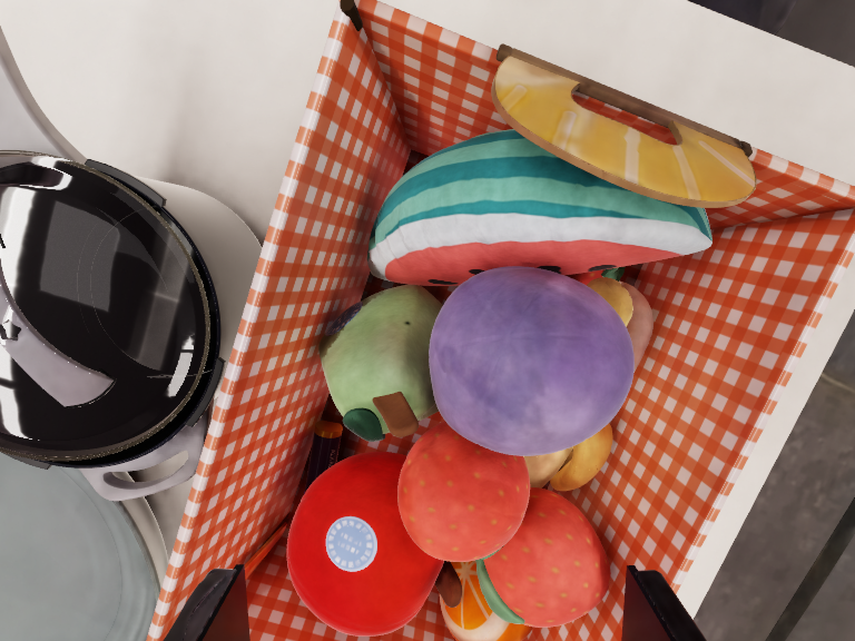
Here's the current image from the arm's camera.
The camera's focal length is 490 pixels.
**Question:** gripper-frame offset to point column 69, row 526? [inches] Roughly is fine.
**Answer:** left 8, down 3 and forward 5

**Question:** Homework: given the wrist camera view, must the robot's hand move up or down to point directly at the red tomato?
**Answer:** down

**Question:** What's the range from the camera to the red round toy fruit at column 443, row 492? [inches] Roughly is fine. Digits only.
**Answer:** 7

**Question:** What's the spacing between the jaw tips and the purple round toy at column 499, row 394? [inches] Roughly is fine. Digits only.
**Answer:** 2

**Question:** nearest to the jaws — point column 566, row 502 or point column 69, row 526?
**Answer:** point column 566, row 502

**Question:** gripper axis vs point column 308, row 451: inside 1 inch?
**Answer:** No

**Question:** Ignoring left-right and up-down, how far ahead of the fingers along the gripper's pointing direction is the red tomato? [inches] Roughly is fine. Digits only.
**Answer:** 2

